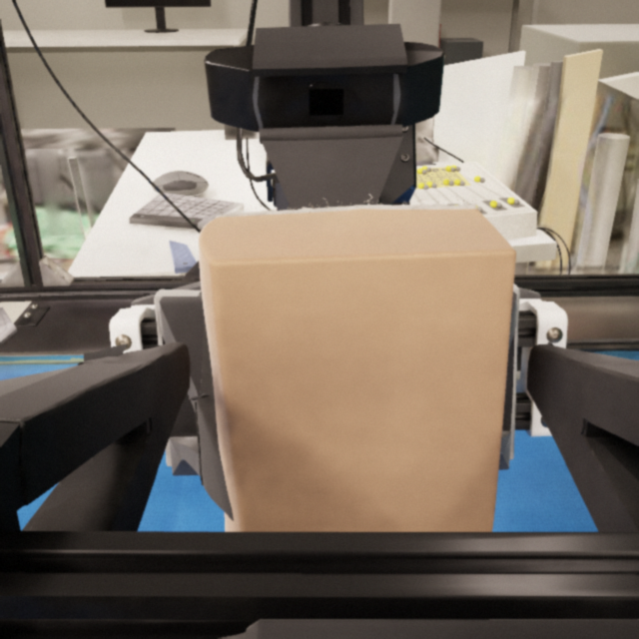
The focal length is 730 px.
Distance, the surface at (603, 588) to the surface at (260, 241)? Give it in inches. Roughly 3.6 inches
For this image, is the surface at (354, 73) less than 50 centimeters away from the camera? Yes
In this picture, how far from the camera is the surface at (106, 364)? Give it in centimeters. Roughly 12.7 centimeters
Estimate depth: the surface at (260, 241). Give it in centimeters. Roughly 14.6 centimeters
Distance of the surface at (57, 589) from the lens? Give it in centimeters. Roughly 7.4 centimeters
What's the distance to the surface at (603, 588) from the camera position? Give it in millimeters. Roughly 75 millimeters
